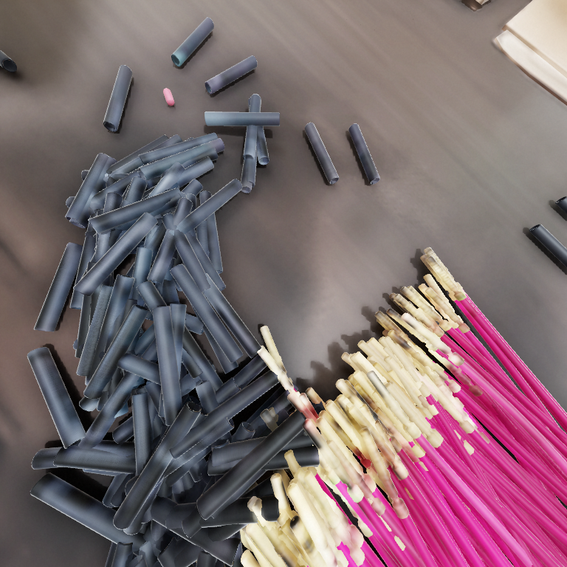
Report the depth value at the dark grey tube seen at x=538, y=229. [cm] 8.4
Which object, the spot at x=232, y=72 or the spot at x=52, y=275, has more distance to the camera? spot at x=232, y=72
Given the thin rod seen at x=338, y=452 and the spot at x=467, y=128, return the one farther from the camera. spot at x=467, y=128
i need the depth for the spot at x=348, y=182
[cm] 8.2
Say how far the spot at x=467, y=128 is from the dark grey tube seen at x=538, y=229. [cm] 4.9
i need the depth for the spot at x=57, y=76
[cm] 7.6
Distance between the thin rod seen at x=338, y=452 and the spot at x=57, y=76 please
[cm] 13.3
